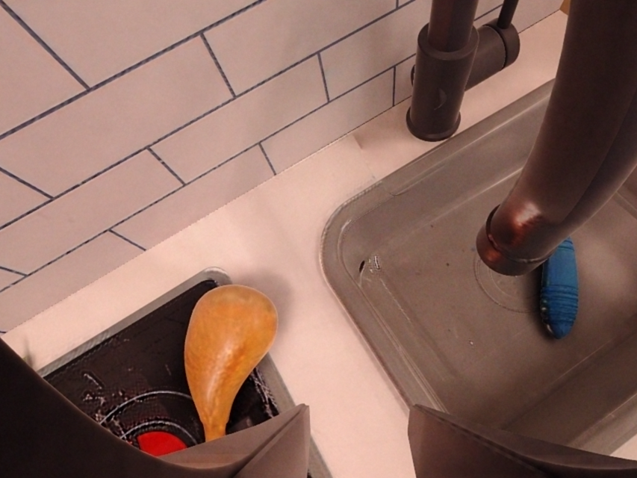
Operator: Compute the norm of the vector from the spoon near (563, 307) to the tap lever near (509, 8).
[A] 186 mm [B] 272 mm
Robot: A
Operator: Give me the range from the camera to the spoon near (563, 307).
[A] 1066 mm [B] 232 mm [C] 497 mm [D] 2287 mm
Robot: B
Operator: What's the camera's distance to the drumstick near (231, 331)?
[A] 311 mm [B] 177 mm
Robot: B
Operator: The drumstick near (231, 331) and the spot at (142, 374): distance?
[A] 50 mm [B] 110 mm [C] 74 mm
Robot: C
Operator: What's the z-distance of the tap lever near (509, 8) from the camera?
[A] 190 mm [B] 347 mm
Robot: A
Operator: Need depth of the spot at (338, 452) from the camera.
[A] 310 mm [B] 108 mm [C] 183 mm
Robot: C
